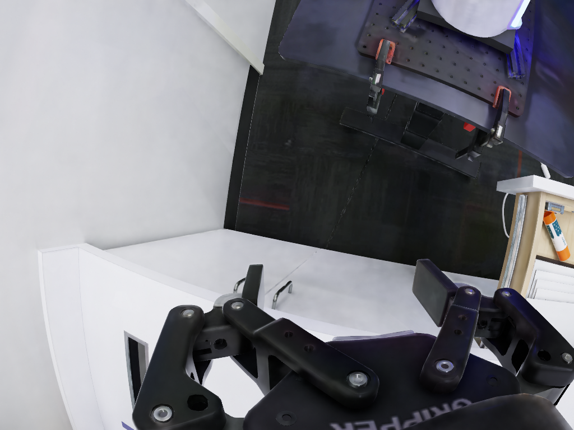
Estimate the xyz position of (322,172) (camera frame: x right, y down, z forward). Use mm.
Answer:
(153, -185, 1242)

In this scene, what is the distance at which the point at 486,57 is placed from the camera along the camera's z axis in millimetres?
360

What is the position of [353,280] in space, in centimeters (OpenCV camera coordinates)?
(17.8, 17.6, 75.4)

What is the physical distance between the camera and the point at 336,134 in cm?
121.5

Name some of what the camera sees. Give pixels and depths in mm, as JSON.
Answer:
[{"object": "glue stick", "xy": [552, 219], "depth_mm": 381}]

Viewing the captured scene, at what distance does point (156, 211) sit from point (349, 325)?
0.645 metres

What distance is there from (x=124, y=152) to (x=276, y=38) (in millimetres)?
1014

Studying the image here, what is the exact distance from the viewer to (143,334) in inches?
19.30

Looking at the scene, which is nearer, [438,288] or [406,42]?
[438,288]

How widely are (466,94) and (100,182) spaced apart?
78.3cm

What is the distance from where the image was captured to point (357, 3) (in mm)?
430

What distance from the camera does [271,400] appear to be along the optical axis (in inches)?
2.61

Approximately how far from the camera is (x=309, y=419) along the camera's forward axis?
6.0 cm

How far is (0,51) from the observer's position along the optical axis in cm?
27.5

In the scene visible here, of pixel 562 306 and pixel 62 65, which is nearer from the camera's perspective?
pixel 562 306

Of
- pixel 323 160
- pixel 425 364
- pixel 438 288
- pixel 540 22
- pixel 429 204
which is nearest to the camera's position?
pixel 425 364

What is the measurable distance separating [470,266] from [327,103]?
3.111 feet

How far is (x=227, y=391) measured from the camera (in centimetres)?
44.0
